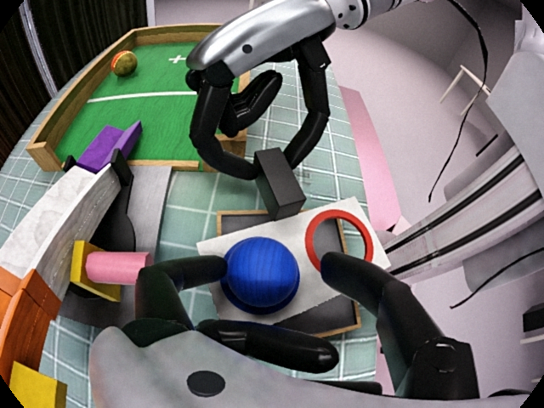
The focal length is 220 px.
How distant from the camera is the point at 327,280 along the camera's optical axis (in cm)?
10.4

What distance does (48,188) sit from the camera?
0.611 ft

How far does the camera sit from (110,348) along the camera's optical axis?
25mm

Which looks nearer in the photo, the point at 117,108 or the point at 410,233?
the point at 117,108

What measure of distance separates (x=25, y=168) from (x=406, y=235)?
654 millimetres

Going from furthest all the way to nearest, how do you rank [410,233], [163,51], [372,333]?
1. [163,51]
2. [410,233]
3. [372,333]

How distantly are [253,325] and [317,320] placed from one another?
4.49 inches

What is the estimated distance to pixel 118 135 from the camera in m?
0.227

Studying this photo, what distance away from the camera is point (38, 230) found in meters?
0.095

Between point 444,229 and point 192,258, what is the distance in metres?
0.330

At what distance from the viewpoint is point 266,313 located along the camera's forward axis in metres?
0.121

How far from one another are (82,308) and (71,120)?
0.297m

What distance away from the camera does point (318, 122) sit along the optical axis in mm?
146

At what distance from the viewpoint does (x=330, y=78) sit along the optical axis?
40.4cm

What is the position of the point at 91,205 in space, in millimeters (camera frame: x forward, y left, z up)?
(133, 141, -1)

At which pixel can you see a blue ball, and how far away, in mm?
(271, 263), 109 mm

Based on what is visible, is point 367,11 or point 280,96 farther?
point 280,96

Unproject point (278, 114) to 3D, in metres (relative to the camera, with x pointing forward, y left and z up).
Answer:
(0.309, -0.009, 0.133)
